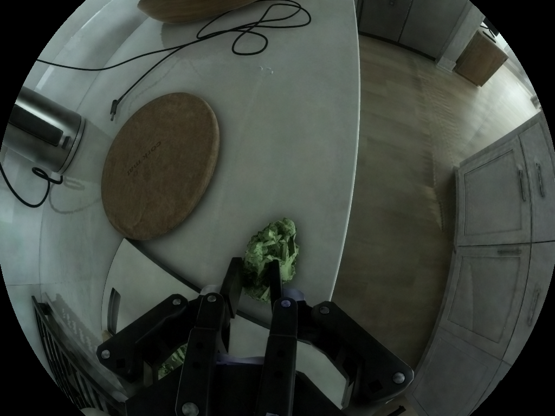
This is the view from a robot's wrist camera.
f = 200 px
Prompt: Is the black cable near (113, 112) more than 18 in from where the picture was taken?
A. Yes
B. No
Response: B.

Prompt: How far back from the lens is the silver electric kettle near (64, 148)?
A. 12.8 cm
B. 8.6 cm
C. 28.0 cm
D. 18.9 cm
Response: D.

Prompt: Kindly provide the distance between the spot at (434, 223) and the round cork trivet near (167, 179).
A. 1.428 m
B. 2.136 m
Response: A.

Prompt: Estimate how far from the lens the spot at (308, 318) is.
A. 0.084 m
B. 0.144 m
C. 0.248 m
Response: A.

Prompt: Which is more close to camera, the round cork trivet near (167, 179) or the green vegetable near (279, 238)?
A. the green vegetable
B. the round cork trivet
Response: A.

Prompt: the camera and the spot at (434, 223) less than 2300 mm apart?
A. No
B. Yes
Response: B.

